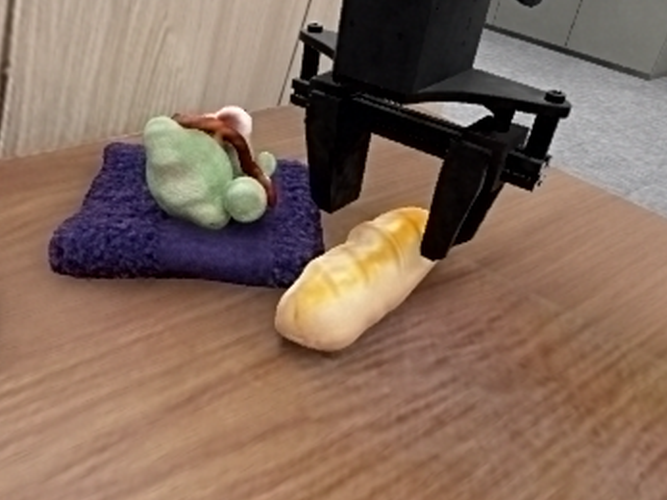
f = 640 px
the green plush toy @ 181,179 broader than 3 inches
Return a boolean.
False
